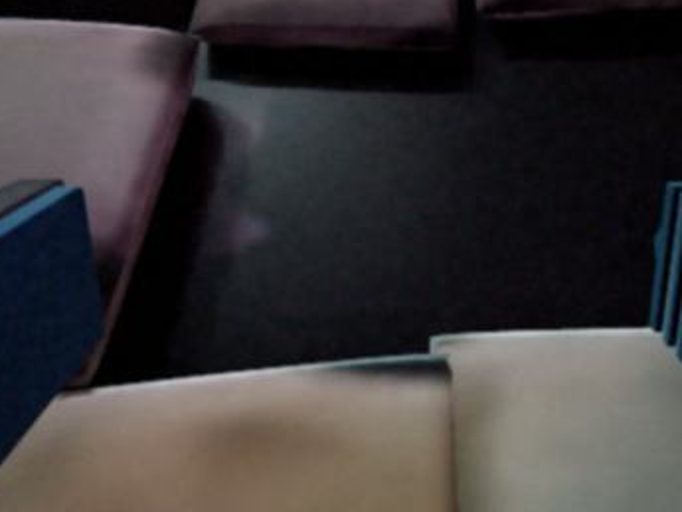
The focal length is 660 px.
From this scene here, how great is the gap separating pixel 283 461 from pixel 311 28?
0.369ft

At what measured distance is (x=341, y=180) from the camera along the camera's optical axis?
14.5 centimetres

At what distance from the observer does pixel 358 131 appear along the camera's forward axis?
15.4 cm

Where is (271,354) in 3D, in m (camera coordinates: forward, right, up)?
(0.121, -0.013, -0.018)

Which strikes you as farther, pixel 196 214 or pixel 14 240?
pixel 196 214

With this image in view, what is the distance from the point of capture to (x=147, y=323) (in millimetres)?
128

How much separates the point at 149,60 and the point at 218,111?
0.069 ft

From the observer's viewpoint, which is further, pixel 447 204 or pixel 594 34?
pixel 594 34

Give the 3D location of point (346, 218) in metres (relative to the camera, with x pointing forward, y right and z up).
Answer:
(0.139, 0.001, 0.008)

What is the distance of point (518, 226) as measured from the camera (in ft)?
0.438

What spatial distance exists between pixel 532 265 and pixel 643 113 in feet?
0.174

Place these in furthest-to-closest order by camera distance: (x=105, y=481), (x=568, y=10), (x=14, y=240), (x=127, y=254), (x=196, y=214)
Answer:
1. (x=568, y=10)
2. (x=196, y=214)
3. (x=127, y=254)
4. (x=105, y=481)
5. (x=14, y=240)

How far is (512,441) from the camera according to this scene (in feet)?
0.311

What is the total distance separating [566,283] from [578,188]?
0.98 inches

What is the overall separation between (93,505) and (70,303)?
1.18 inches

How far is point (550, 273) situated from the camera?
0.414 ft

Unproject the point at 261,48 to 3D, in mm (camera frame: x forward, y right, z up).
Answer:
(176, -21, 56)

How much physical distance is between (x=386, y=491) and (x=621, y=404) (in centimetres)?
3.7

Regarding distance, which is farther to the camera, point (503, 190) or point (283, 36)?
point (283, 36)

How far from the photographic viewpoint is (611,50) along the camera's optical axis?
16.3cm

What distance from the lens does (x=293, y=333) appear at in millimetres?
124

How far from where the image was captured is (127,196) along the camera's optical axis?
0.127 meters

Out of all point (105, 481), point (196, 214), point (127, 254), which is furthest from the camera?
point (196, 214)
